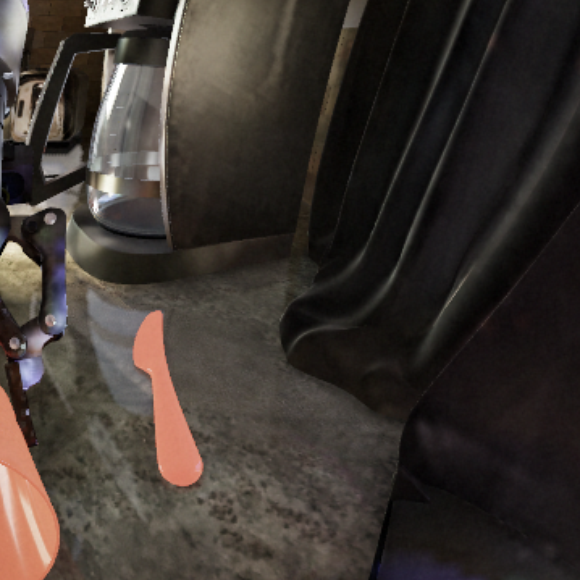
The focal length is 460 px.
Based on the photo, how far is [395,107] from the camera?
16.48 inches

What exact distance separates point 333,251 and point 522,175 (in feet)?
0.730

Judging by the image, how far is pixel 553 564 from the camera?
15.4cm

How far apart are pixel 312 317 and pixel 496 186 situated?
0.575 feet

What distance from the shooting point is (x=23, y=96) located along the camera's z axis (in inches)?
34.05

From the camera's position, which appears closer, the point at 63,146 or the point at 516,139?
the point at 516,139

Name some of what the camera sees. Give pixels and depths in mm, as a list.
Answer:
- orange knife (175,437): 229 mm

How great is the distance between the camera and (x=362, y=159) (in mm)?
442

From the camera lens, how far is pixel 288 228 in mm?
484

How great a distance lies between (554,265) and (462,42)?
8.58 inches

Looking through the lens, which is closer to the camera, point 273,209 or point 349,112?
point 273,209

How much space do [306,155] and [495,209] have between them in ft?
0.674

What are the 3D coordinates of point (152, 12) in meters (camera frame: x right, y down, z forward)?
(-0.119, -0.212, 0.308)

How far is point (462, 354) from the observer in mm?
198

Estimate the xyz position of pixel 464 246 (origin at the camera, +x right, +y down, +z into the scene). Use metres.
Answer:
(0.140, -0.037, 0.352)

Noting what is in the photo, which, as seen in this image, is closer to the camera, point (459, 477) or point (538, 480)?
point (538, 480)

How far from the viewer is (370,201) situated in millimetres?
484

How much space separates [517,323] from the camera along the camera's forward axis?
0.585 ft
